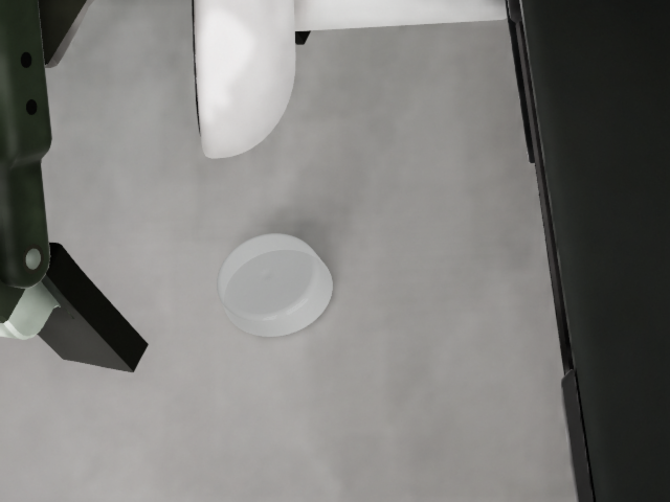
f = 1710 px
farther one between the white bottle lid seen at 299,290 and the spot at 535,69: the white bottle lid seen at 299,290
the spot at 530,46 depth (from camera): 16.9 centimeters
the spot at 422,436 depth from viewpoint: 39.2 centimeters
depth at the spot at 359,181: 44.2 centimeters
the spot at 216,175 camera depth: 45.9 centimeters
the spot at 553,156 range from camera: 16.1 centimeters
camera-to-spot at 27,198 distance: 32.9 centimeters
